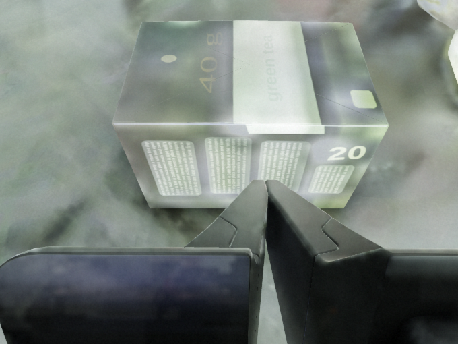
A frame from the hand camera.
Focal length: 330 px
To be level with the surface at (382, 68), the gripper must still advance 22.8 cm.
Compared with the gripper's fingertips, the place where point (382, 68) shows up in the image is higher.
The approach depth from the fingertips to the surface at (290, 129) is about 5.1 cm.
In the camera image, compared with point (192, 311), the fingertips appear higher.
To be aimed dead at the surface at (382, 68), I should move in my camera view up.
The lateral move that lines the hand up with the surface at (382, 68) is 13.0 cm to the right.
